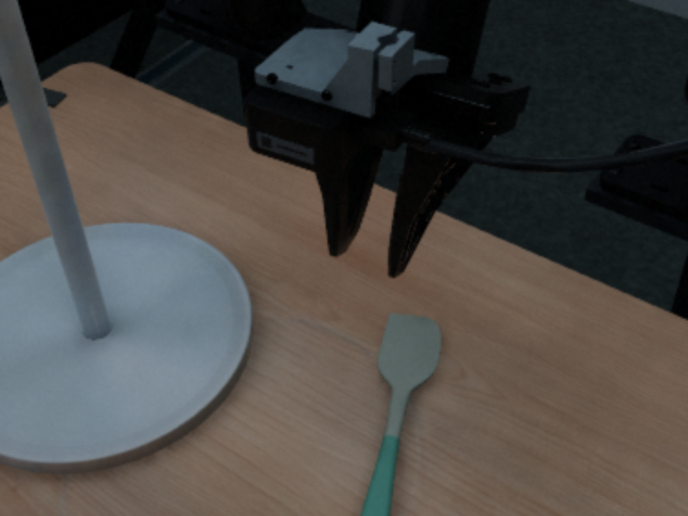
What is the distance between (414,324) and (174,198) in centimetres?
22.9

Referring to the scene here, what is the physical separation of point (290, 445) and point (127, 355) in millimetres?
126

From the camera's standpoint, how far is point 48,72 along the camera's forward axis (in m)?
1.982

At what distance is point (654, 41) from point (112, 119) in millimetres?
1504

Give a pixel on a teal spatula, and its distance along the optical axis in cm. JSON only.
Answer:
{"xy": [414, 344], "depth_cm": 64.0}

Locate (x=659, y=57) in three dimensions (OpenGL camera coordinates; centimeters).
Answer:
(66.1, 42.0, -197.1)

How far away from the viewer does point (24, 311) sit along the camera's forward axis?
0.665 meters

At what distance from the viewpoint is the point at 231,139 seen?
2.659ft

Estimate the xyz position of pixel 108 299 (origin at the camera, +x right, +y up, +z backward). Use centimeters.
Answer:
(-16.2, -2.8, -67.0)

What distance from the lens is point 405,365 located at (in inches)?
24.72

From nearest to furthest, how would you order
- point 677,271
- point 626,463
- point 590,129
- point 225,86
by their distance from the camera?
point 626,463, point 677,271, point 590,129, point 225,86

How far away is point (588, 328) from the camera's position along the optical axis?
0.650 m

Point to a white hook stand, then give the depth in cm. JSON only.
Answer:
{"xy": [55, 337], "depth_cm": 64.7}

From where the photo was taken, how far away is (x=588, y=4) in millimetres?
2130

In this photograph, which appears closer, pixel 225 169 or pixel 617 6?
pixel 225 169

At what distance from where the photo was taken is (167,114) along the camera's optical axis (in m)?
0.839

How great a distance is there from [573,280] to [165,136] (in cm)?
36.3

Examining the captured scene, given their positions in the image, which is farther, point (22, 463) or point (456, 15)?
point (22, 463)

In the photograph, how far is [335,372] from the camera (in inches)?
24.89
